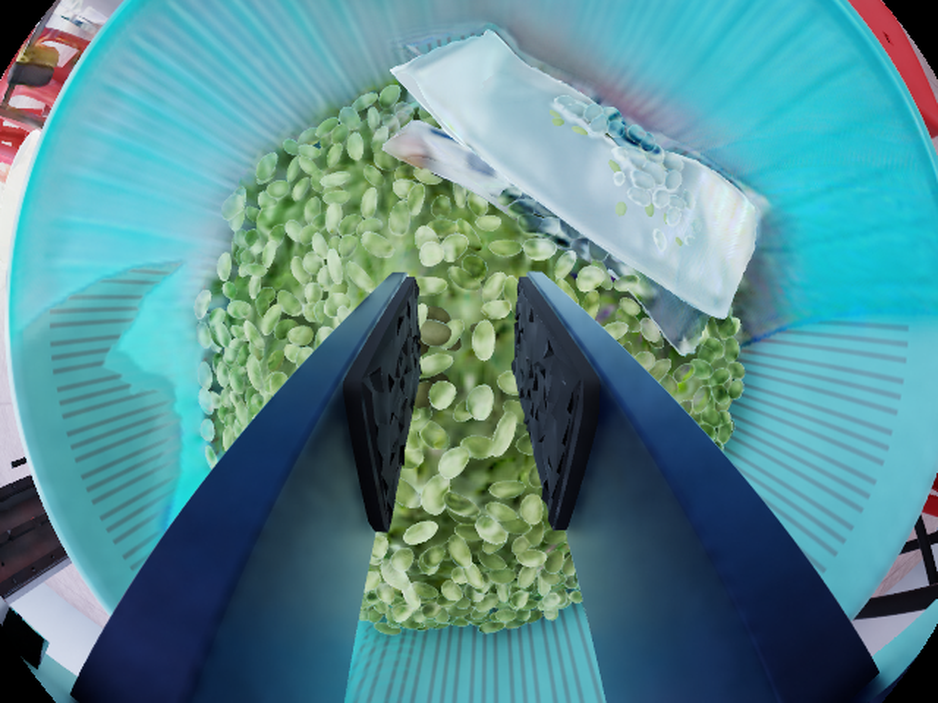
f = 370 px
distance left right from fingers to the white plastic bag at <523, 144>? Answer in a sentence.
The sideways correction needed to align the end effector with the white plastic bag is 1.0 in right.
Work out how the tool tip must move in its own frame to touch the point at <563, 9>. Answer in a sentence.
Expressed in the hand's own frame, the displacement to the point at <563, 9> is 1.9 in right, 5.3 in up and 4.0 in forward.
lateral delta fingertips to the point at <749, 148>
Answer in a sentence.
In the left-right direction, the point at <749, 148> is displaced from the claw by 5.5 in right.
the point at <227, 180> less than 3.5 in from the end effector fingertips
No
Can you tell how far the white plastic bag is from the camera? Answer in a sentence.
In camera coordinates, the white plastic bag has a depth of 5.8 in.
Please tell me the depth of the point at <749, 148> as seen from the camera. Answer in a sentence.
The point at <749, 148> lies at roughly 5.1 in from the camera.
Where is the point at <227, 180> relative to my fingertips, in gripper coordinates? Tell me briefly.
Go 5.7 in left, 2.1 in up and 4.9 in forward.
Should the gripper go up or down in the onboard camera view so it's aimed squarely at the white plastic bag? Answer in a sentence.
In the wrist camera frame, the gripper points at the white plastic bag by going up.
